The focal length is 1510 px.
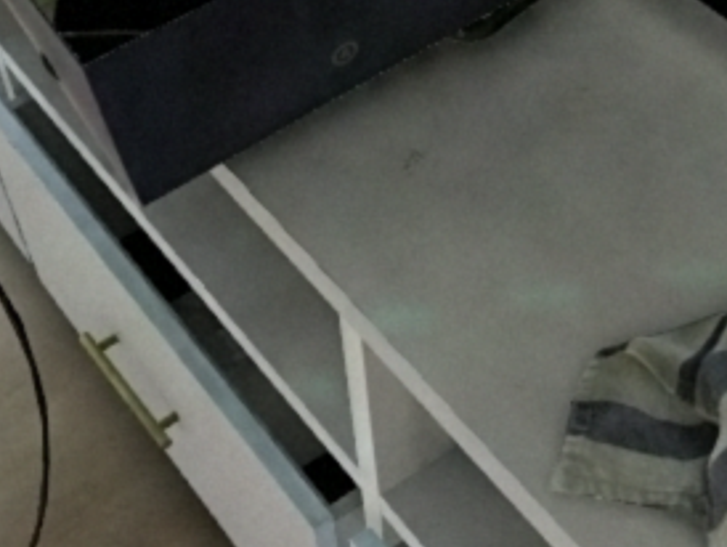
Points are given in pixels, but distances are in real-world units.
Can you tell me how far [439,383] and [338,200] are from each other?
0.434 ft

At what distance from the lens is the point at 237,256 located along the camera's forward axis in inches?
42.08

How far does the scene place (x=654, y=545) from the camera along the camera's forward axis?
27.43 inches

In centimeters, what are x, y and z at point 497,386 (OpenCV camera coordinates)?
(6.5, 5.5, 75.3)

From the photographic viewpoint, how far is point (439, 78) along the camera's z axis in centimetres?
88.5

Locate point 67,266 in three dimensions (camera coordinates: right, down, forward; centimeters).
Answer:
(-25.0, -0.5, 126.2)

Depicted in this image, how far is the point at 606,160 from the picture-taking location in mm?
838

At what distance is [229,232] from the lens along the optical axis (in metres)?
1.083

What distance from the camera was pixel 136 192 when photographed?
2.733ft

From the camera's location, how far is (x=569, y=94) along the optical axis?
2.853 ft

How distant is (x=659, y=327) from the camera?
76.8cm

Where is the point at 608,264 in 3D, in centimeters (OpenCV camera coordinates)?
(12.6, -0.5, 79.4)

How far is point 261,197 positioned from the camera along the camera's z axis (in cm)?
83.7
